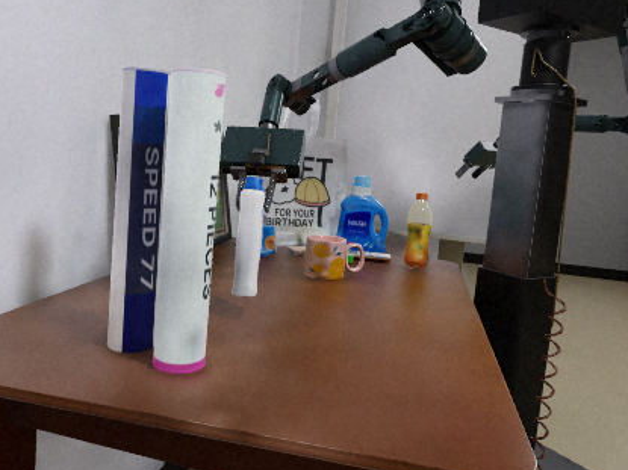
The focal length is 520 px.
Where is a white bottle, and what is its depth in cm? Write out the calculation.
Pixel: (253, 213)
Opposite edges: (244, 297), (254, 176)
Size in the image = √((254 − 244)² + (297 − 176)²) = 121 px
True size ≈ 20.7 cm
Distance = focal length × true size / size in the image = 520 × 20.7 / 121 = 89.0 cm
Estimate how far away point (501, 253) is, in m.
1.277
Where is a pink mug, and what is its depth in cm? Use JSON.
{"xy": [329, 253], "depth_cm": 123.8}
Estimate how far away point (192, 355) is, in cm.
68.7
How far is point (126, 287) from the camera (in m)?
0.730
